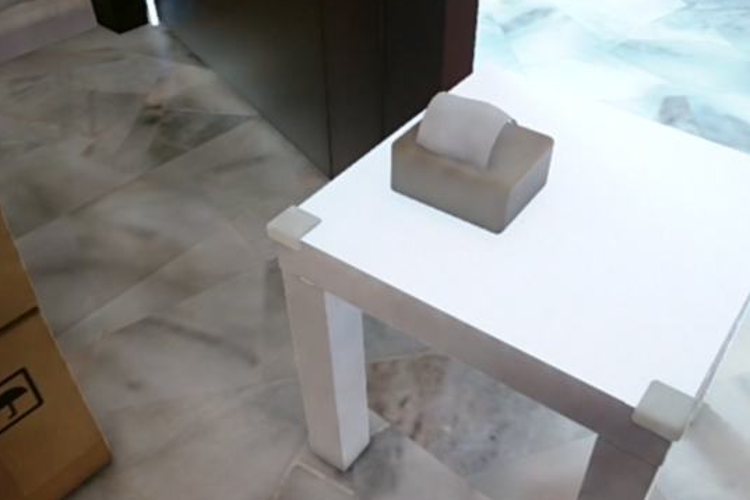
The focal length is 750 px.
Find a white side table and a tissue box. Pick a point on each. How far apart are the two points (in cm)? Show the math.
White side table: pixel (679, 236), depth ≈ 62.5 cm
Tissue box: pixel (483, 152), depth ≈ 59.1 cm
Gap across the image ≈ 17.7 cm
Depth gap = 62.5 - 59.1 = 3.4 cm
Total distance = sqrt(gap across the image^2 + depth gap^2) = sqrt(17.7^2 + 3.4^2) = 18.0 cm
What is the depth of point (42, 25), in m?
1.47
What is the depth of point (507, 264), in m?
0.59
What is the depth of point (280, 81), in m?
1.20
